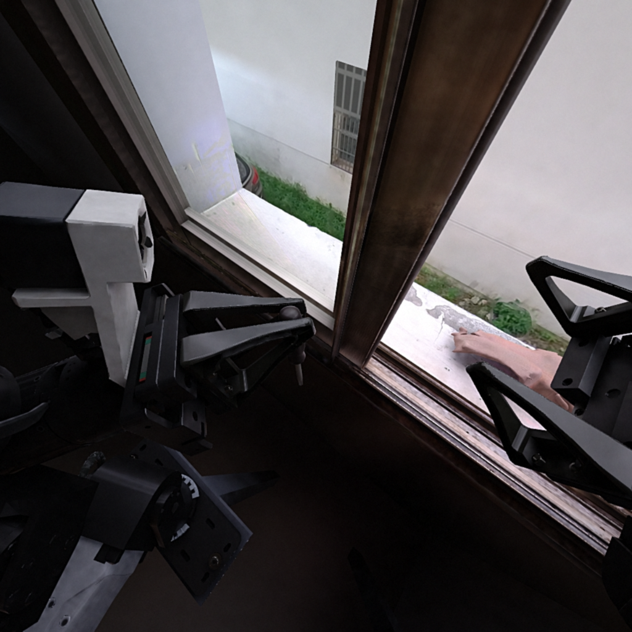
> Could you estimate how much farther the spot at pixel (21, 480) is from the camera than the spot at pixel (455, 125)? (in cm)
3.5 cm.
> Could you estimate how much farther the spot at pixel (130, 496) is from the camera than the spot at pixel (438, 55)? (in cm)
13.7 cm.
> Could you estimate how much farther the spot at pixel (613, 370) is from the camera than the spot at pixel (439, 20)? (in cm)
7.0 cm.
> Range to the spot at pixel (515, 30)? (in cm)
9.2 cm.
